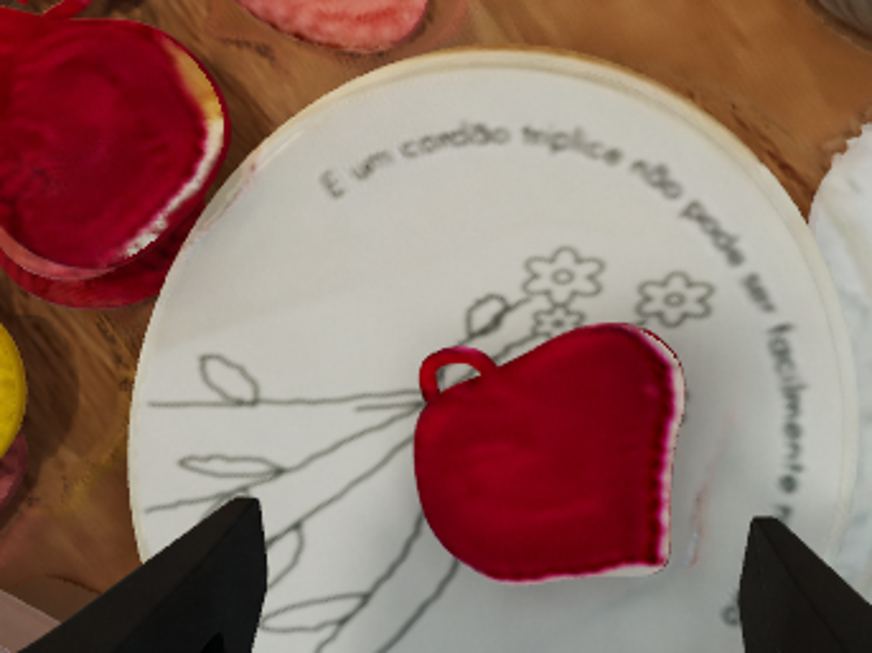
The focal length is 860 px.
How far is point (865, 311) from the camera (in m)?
0.192
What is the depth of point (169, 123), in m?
0.175
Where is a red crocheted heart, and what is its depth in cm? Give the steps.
Pixel: (497, 458)
Edge pixels: (415, 464), (676, 445)
Size in the image = √((676 − 415)² + (464 − 445)²) = 262 px
Actual size ≈ 5.2 cm
Distance from the camera = focal length × actual size / size in the image = 860 × 5.2 / 262 = 17.1 cm
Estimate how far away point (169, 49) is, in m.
0.175
